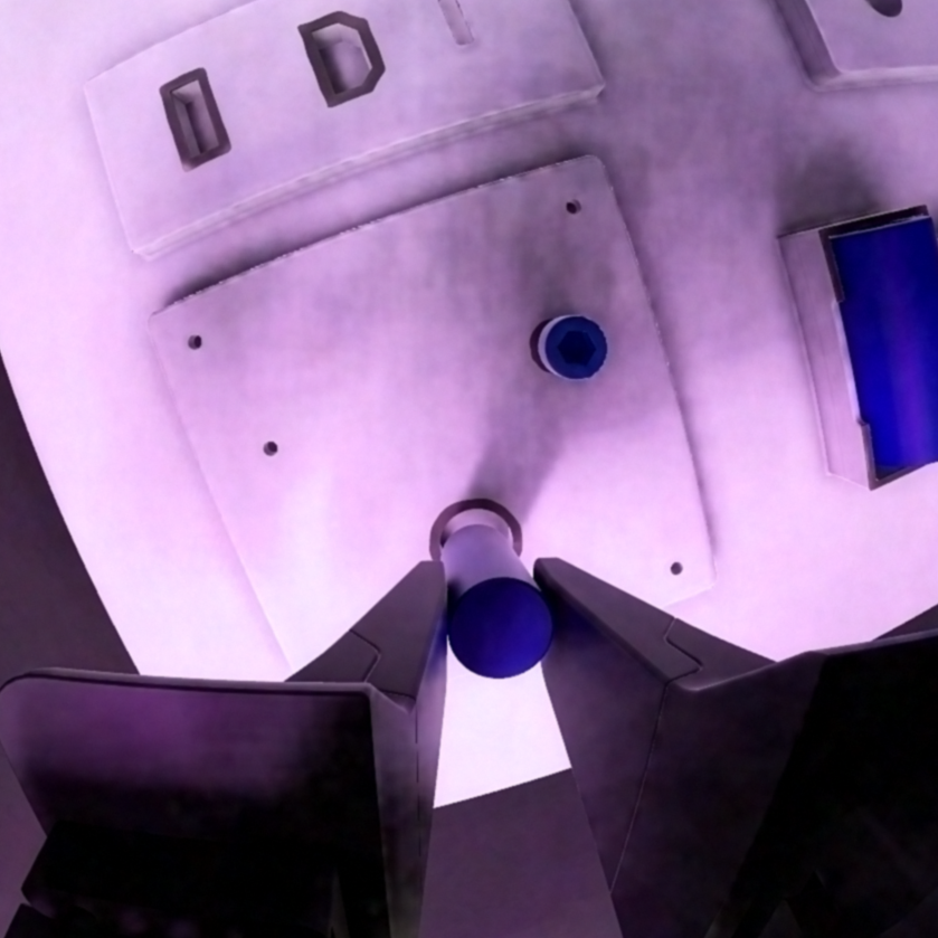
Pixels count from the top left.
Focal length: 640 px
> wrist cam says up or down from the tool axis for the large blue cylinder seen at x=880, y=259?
Up
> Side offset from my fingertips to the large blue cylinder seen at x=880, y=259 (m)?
Right 0.092 metres
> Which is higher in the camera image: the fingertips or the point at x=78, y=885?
The fingertips
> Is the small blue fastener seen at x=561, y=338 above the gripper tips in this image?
Yes
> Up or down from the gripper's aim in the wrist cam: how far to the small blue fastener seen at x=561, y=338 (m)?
Up 0.041 metres
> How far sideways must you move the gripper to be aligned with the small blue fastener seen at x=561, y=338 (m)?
Right 0.017 metres
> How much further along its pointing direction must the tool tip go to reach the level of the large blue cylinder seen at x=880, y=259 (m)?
~0.021 metres
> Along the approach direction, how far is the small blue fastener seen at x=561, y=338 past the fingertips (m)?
~0.022 metres
